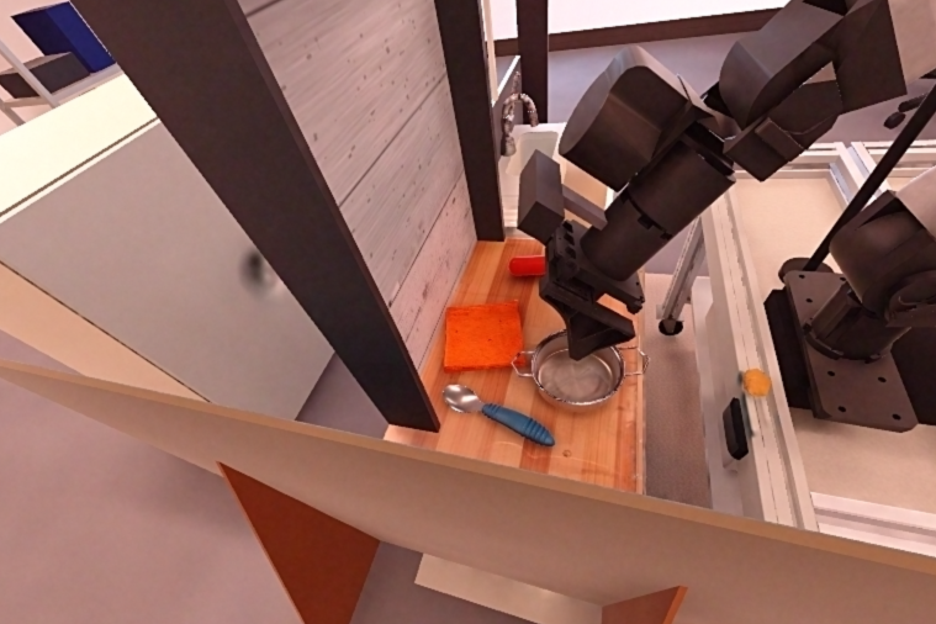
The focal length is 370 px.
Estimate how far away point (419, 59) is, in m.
0.355
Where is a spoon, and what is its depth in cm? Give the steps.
Pixel: (511, 417)
Edge pixels: (442, 391), (552, 436)
Apparent span = sqrt((552 - 442)^2 + (436 - 391)^2) = 119 px
True span: about 13.1 cm
Depth = focal length * true span / apparent span = 370 * 13.1 / 119 = 40.7 cm
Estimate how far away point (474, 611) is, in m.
0.730
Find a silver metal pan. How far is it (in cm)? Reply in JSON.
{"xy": [559, 366], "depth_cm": 42.7}
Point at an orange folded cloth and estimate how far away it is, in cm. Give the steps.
Pixel: (479, 326)
Edge pixels: (445, 340), (521, 332)
Apparent span = sqrt((521 - 445)^2 + (340 - 332)^2) = 76 px
True span: about 9.5 cm
Depth = focal length * true span / apparent span = 370 * 9.5 / 76 = 46.2 cm
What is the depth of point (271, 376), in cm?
92.0
